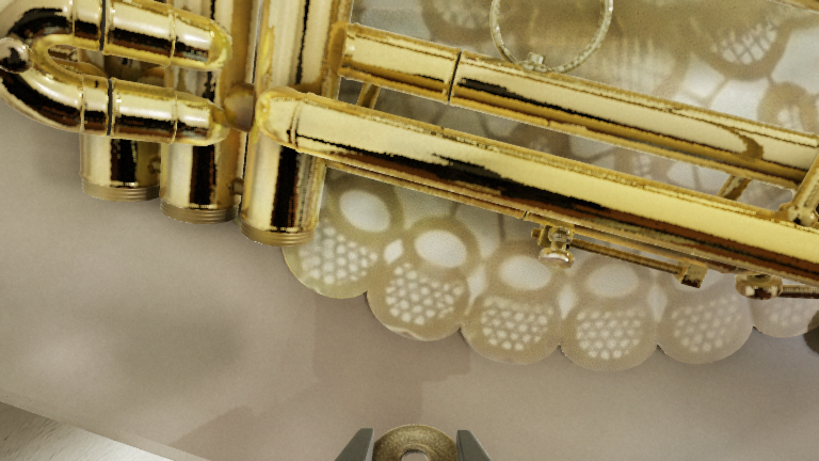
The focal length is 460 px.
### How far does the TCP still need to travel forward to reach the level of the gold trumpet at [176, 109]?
About 2.8 centimetres, forward only.

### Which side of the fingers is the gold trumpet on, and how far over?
Around 5.6 centimetres to the left.

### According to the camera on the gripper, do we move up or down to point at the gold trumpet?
Up in the wrist-cam view.

